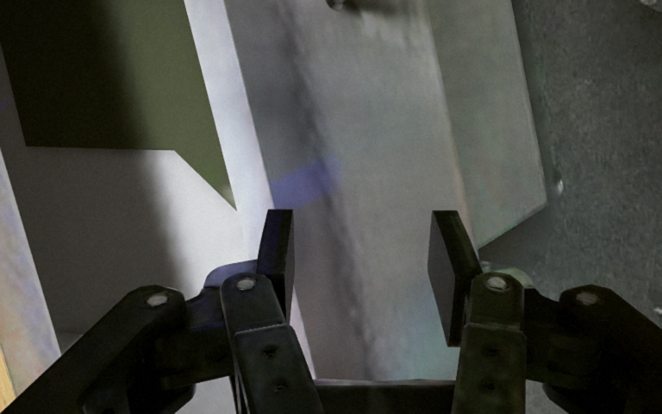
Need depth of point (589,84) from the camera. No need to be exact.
About 37 inches
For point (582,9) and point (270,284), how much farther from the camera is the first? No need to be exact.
About 31 inches
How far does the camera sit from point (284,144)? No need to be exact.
About 8 inches
